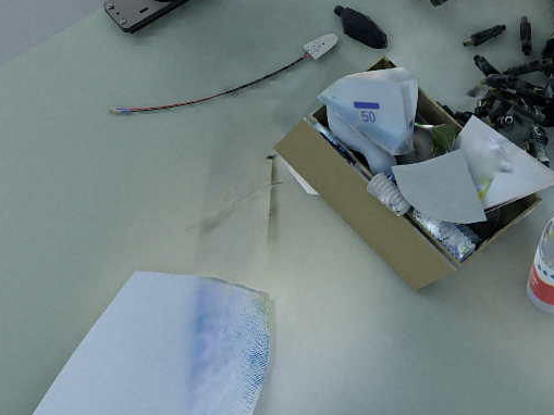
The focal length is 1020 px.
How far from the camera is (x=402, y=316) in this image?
1293 mm

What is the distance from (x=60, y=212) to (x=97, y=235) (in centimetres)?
6.8

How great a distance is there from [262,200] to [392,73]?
24.6 cm

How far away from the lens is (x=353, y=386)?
125.0 centimetres

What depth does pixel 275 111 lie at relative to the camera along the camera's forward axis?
4.845 feet

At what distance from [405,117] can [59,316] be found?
52.2 centimetres

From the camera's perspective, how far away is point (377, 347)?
1274mm

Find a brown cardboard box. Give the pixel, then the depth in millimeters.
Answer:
(314, 150), 1367 millimeters

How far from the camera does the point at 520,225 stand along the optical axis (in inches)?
53.10

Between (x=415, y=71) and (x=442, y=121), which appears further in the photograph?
(x=415, y=71)

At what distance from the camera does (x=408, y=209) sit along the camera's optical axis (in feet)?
4.376

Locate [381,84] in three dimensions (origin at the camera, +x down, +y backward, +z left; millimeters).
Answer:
(-161, -1329, -136)

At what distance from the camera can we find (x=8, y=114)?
1.511 meters

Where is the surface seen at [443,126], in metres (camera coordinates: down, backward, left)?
(-0.103, -1.299, -0.212)

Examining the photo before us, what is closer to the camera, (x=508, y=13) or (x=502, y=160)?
(x=502, y=160)

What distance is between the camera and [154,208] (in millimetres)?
1407

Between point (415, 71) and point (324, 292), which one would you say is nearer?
point (324, 292)

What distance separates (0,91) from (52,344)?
0.436 m
